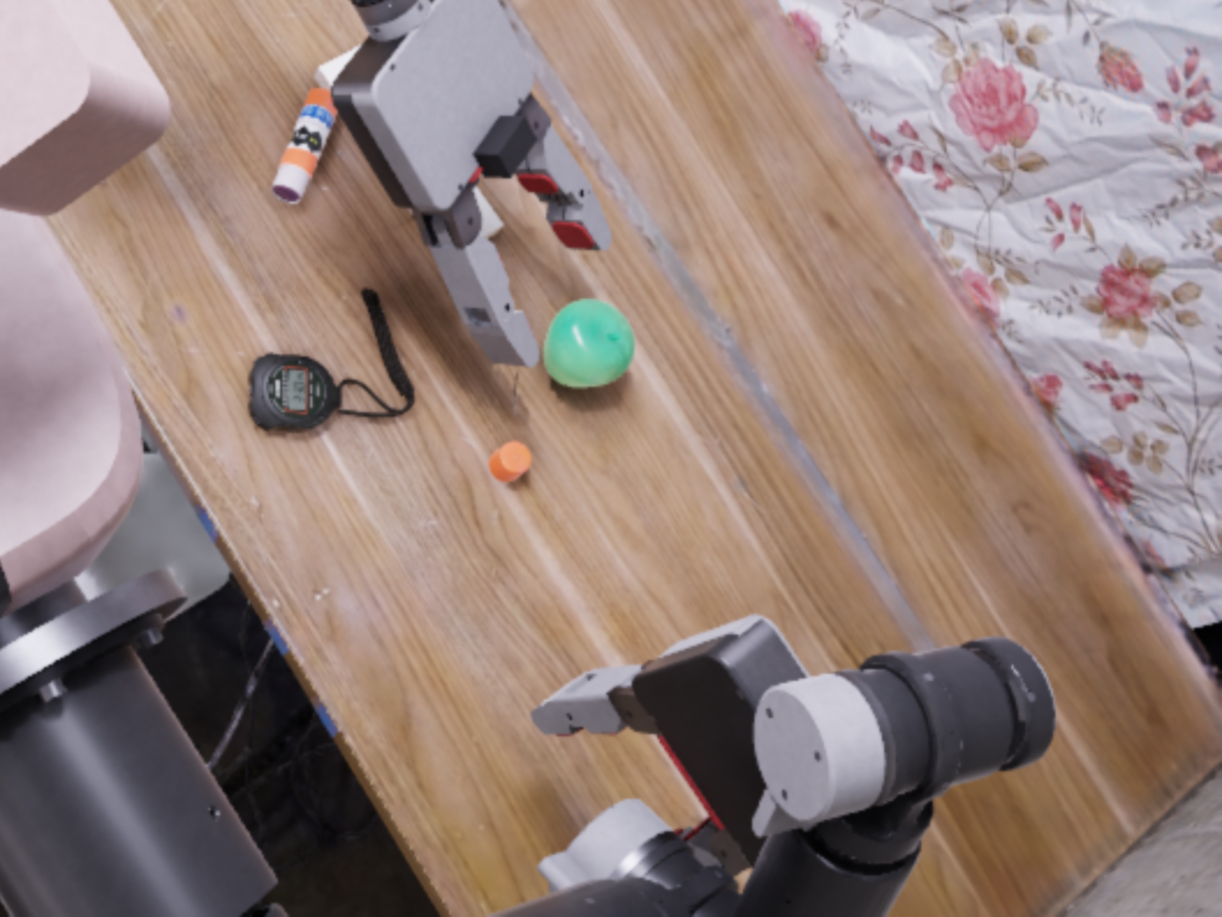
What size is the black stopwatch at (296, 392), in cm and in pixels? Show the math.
True size ≈ 7.2 cm
Edges: (249, 392), (341, 392)
Size in pixels = 341 - 249 = 92 px
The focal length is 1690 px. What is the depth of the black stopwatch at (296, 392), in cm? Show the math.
Distance = focal length × true size / size in pixels = 1690 × 7.2 / 92 = 132.3 cm
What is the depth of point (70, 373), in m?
0.696
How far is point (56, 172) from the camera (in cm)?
56.1
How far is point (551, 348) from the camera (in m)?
1.333
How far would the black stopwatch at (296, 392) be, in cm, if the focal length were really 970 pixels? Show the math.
Distance = focal length × true size / size in pixels = 970 × 7.2 / 92 = 75.9 cm
